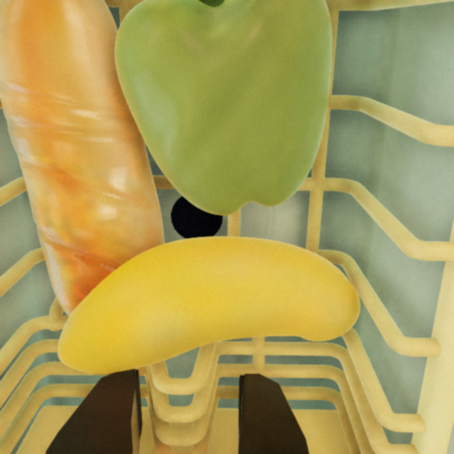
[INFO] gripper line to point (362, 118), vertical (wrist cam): up: 8 centimetres
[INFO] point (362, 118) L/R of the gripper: right
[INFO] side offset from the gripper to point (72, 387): left: 4 centimetres
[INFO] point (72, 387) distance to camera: 17 centimetres
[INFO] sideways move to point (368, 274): right: 6 centimetres
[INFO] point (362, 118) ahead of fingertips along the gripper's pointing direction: 3 centimetres
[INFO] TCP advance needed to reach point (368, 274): 2 centimetres
